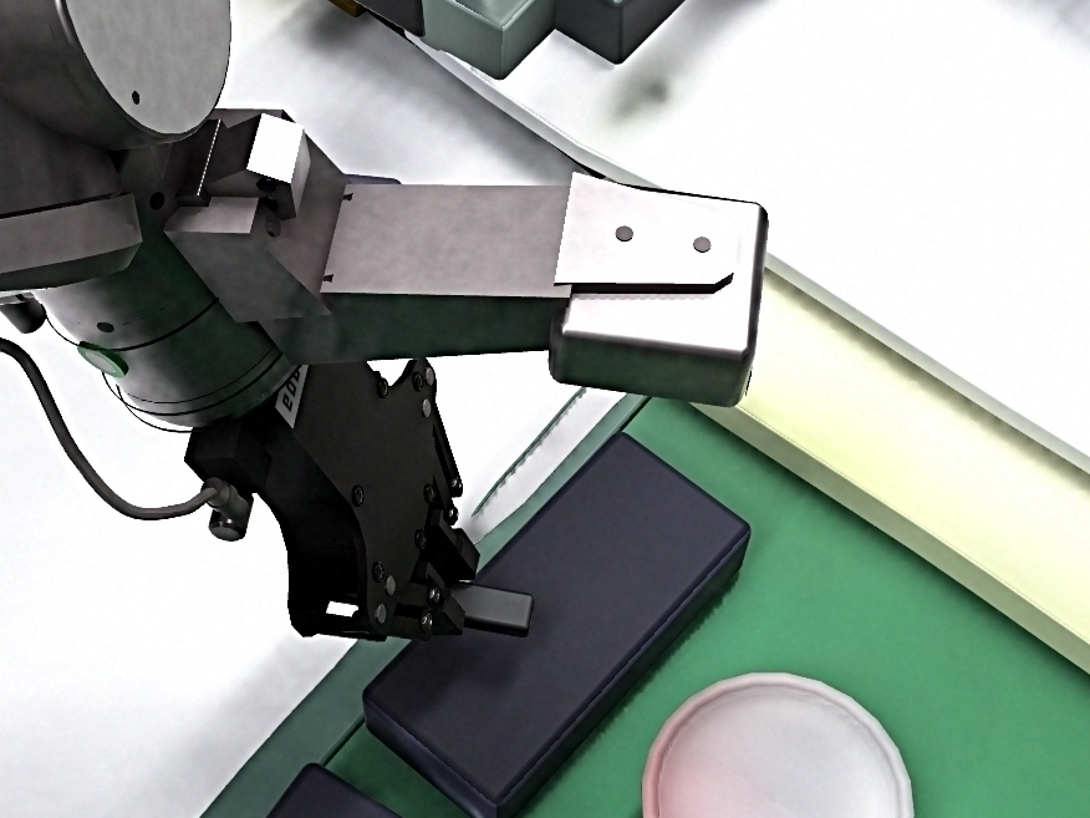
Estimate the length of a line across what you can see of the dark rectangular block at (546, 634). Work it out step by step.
Actual size ≈ 14.1 cm
Edge pixels: (420, 774), (688, 478)
Size in the image = √((688 − 420)² + (774 − 478)²) = 399 px
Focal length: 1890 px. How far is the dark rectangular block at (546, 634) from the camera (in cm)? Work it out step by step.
Depth = focal length × actual size / size in the image = 1890 × 14.1 / 399 = 66.8 cm
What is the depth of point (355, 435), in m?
0.525
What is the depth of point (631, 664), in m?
0.638
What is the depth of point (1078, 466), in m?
0.674
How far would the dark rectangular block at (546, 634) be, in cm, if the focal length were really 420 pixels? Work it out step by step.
Depth = focal length × actual size / size in the image = 420 × 14.1 / 399 = 14.8 cm
